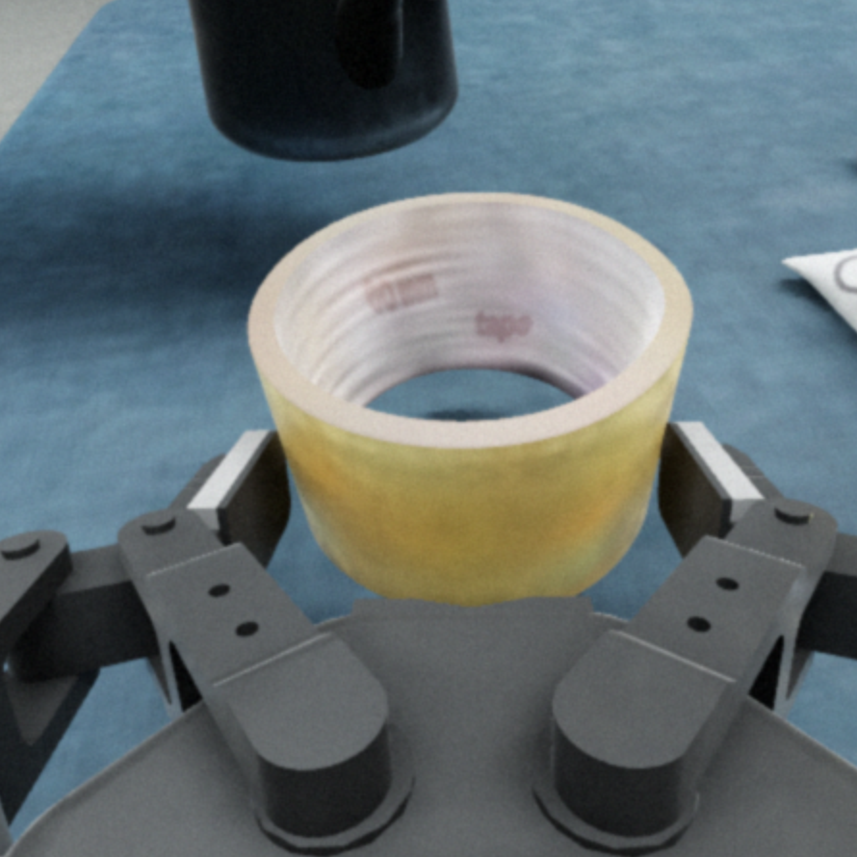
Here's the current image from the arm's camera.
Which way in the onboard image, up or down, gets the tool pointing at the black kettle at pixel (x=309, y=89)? For pointing at the black kettle, the required shift in the wrist image is up.
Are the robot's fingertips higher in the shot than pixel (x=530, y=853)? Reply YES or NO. YES.
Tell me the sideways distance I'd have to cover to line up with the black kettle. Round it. Laterally, the black kettle lies away from the gripper tips by 0.05 meters left.
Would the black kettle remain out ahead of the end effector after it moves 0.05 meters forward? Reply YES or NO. YES.
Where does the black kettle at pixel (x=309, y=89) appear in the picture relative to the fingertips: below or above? In the picture, the black kettle at pixel (x=309, y=89) is above the fingertips.
